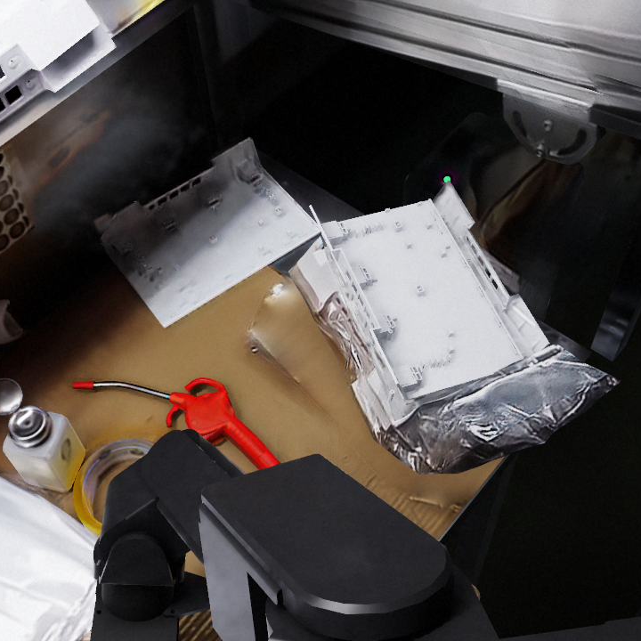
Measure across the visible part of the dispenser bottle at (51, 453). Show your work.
Real span ≈ 6.7 cm
Edge pixels: (18, 472), (78, 438)
Apparent span = √((78 − 18)² + (472 − 438)²) = 69 px
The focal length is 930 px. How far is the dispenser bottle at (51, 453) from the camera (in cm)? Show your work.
Depth = focal length × real span ÷ apparent span = 930 × 6.7 ÷ 69 = 90.3 cm
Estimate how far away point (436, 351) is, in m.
0.923
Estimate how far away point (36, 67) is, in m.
0.665
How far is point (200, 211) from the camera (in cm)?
114.2
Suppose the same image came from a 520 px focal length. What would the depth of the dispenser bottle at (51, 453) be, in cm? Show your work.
Depth = focal length × real span ÷ apparent span = 520 × 6.7 ÷ 69 = 50.5 cm
